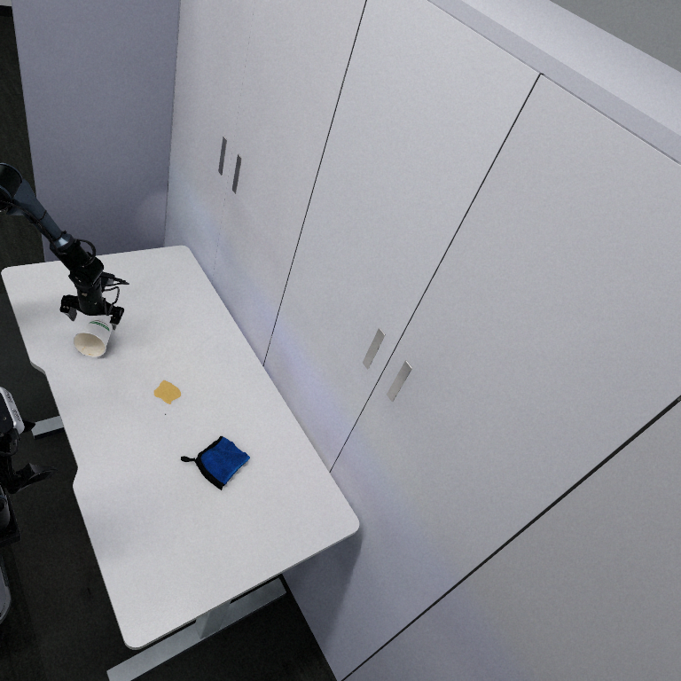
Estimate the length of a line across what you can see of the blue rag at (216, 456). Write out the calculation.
Actual size ≈ 11.5 cm
Edge pixels: (202, 473), (230, 440)
Apparent size = √((230 − 202)² + (473 − 440)²) = 43 px
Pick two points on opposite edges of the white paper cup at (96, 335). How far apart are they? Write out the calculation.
Actual size ≈ 8.3 cm
Edge pixels: (86, 325), (106, 345)
Apparent size = √((106 − 86)² + (345 − 325)²) = 28 px
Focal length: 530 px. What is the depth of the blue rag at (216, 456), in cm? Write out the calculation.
Depth = focal length × actual size / apparent size = 530 × 11.5 / 43 = 141.7 cm
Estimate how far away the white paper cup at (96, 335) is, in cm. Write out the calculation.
Depth = focal length × actual size / apparent size = 530 × 8.3 / 28 = 157.1 cm
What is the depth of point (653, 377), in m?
0.708
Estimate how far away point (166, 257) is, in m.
1.869
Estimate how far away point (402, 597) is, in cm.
133.6
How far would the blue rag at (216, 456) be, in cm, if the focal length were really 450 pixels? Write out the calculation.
Depth = focal length × actual size / apparent size = 450 × 11.5 / 43 = 120.3 cm
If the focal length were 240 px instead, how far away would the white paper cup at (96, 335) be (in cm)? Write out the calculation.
Depth = focal length × actual size / apparent size = 240 × 8.3 / 28 = 71.1 cm
